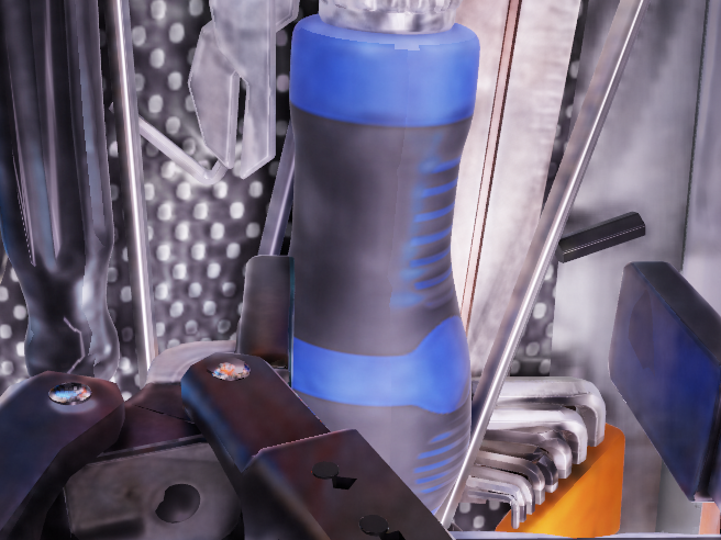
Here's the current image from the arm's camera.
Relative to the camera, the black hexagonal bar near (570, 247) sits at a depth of 207 millimetres.
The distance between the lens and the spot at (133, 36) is 189 millimetres.
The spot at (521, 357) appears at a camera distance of 224 millimetres.
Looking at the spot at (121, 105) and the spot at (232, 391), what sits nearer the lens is the spot at (232, 391).
